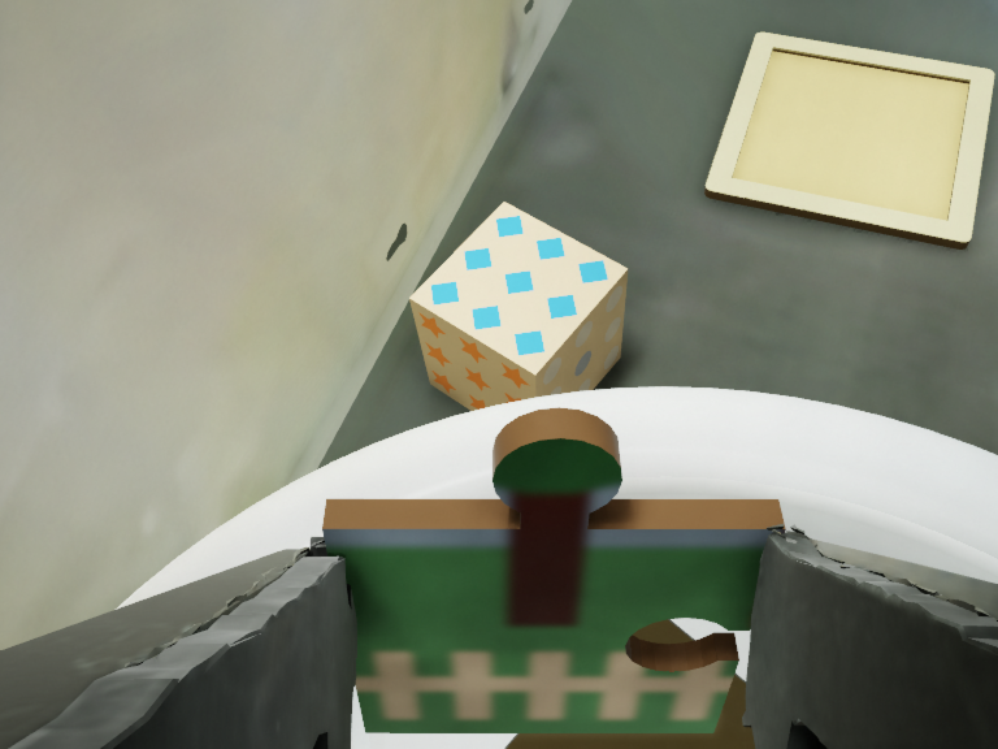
Question: Give me the range from the camera to the puzzle board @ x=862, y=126.
Answer: 0.464 m

Question: Fingertips to the wooden cube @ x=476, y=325: how far?
Answer: 0.281 m

Question: sideways offset the puzzle board vs gripper
Answer: 0.161 m to the right

